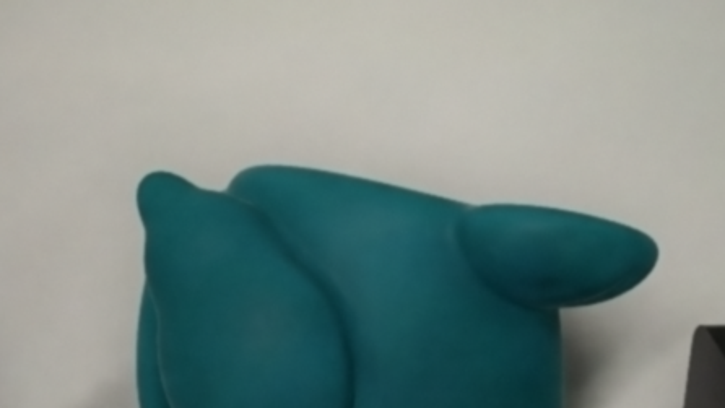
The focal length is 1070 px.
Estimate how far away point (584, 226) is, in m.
0.110
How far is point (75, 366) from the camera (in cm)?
16.1
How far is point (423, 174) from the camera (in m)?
0.175
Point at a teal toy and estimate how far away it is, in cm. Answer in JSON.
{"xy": [403, 335], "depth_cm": 11.3}
